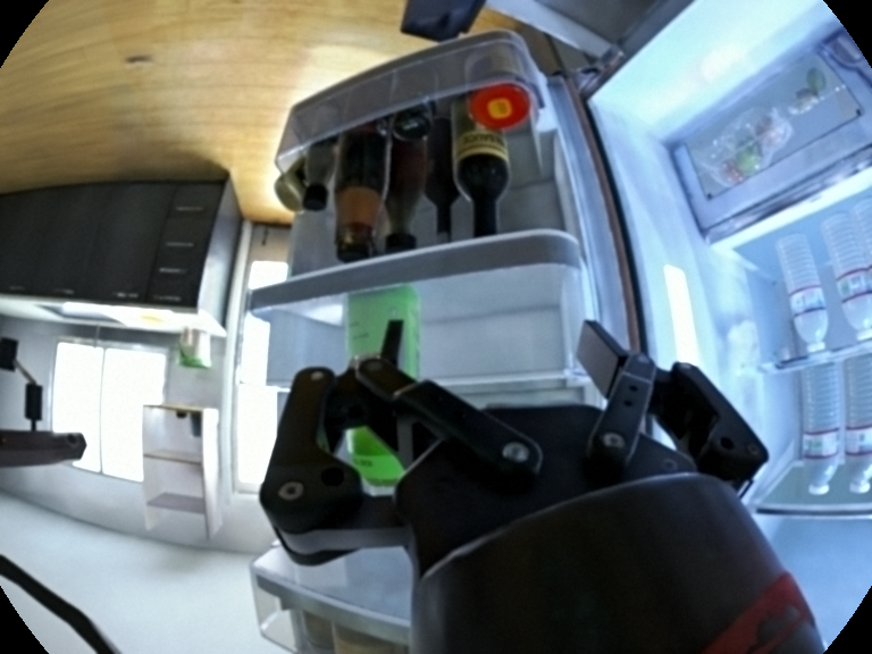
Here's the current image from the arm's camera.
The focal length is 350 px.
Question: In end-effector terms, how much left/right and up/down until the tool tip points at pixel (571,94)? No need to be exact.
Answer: Right: 17cm, up: 20cm.

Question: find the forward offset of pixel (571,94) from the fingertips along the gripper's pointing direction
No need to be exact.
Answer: 33cm.

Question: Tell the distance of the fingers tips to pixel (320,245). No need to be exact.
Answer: 39cm.

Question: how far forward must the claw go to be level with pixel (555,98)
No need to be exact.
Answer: 32cm.

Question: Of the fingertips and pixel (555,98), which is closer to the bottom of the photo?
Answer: The fingertips.

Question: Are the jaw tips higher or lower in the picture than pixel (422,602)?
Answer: Higher.

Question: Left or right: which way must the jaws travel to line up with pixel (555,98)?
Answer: Right.

